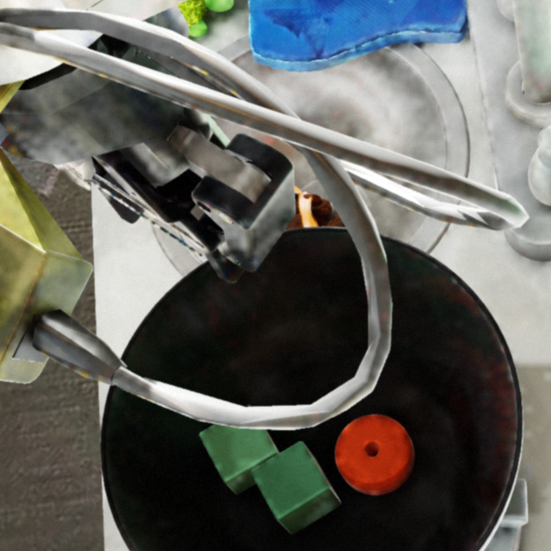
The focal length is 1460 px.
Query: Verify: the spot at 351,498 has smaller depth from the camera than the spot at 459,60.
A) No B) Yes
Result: B
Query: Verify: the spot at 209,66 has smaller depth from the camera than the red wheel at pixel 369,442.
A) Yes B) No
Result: A
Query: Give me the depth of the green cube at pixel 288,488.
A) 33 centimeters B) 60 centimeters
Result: B
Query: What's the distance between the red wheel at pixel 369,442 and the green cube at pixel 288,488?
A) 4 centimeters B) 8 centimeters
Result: A
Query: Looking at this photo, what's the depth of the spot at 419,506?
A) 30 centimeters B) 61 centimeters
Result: B
